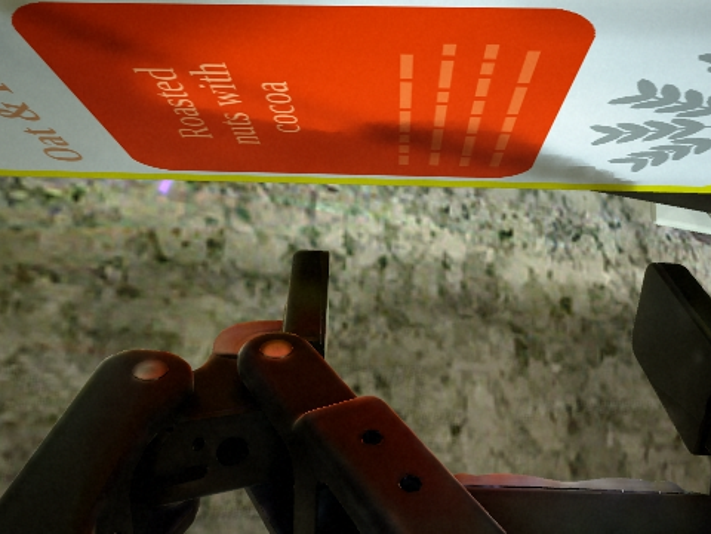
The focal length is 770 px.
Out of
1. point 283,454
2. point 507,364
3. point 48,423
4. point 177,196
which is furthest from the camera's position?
point 507,364

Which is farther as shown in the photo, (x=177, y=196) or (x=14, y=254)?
(x=177, y=196)

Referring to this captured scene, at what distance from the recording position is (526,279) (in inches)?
15.82

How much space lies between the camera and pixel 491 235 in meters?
0.398

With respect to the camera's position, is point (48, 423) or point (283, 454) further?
point (48, 423)

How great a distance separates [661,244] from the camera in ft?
1.450

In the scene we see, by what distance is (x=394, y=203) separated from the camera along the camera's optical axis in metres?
0.380

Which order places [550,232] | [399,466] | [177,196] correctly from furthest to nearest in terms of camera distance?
[550,232], [177,196], [399,466]

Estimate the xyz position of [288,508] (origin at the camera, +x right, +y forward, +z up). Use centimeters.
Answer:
(-1.0, 11.9, -3.7)

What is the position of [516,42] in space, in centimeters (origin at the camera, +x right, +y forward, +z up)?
(2.0, 9.7, 2.8)

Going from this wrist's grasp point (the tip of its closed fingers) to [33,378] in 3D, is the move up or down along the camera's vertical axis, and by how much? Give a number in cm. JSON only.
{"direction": "down", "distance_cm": 4.0}

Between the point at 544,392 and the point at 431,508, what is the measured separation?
326 mm

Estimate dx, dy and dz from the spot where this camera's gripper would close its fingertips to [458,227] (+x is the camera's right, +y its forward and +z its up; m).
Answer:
(0.025, 0.221, 0.023)

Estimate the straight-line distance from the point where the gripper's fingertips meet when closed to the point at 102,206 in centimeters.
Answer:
20.7

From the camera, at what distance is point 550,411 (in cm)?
39.3

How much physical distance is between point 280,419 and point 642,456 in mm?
355

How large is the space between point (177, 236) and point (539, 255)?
0.189m

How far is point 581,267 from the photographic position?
0.417 meters

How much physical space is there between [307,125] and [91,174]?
5.3 centimetres

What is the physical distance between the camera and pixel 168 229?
33.5cm

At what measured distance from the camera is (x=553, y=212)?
0.416 meters

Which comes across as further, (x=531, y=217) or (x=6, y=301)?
(x=531, y=217)

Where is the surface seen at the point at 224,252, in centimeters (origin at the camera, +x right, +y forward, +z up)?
(-5.8, 34.3, 0.6)

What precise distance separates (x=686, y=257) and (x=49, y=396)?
1.141ft

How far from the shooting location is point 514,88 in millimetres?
110

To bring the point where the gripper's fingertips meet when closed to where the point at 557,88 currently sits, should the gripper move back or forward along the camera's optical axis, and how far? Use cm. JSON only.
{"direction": "back", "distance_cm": 6.1}

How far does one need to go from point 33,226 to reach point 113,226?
31mm
